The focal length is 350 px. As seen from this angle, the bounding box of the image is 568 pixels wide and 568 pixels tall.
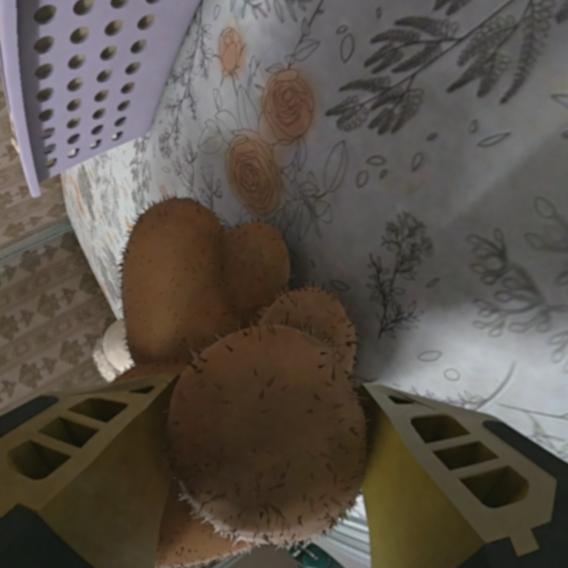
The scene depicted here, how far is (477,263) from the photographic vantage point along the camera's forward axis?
0.090m

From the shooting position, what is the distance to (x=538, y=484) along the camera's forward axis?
0.037 meters

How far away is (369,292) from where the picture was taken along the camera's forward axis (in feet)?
0.425

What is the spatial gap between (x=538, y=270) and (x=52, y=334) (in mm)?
984

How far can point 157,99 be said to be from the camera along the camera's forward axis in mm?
173

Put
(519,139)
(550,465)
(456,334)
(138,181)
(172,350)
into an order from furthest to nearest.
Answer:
(138,181) > (172,350) > (456,334) > (519,139) > (550,465)

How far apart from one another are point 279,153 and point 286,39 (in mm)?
45

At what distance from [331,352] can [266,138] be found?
0.096 meters

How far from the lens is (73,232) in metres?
0.881

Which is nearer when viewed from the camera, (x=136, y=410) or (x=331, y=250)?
(x=136, y=410)

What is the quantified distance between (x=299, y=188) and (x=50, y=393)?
10.9 centimetres

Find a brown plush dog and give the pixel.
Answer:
[252,414]

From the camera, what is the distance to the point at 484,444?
5.3 cm

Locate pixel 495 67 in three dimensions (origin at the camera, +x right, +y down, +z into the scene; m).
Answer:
(0.050, -0.051, 0.061)

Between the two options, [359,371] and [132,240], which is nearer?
[132,240]

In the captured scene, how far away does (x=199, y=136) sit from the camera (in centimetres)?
16.6

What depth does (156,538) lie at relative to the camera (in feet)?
0.225

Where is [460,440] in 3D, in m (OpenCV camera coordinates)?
(0.033, 0.030, 0.056)
